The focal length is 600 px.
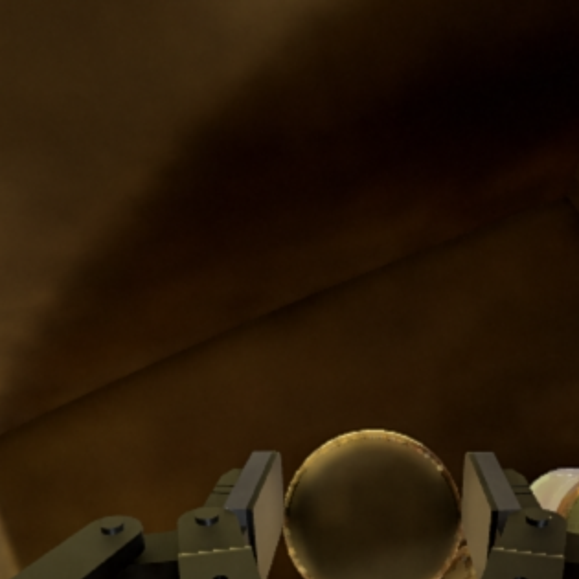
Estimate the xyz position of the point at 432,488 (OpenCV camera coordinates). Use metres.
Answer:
(0.038, 0.053, 0.151)

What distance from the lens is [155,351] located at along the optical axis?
304mm

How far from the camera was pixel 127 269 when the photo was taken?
0.735ft

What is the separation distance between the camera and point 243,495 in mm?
124

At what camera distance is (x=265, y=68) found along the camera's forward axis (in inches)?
6.38

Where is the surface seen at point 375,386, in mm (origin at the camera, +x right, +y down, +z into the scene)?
(43, 49, 296)

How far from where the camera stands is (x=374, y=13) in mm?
156

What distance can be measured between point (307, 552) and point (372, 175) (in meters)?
0.145

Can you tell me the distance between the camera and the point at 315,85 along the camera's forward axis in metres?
0.176

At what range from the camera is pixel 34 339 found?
0.238 m

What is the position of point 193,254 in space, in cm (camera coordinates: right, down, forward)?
(-3.8, -1.4, 23.5)

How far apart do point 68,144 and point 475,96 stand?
0.141 metres

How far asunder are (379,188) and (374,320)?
8.5cm

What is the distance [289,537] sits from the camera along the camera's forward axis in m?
0.152

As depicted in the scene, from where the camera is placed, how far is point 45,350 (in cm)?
25.1

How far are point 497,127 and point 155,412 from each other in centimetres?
21.9

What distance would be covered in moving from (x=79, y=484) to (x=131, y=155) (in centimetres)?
20.8
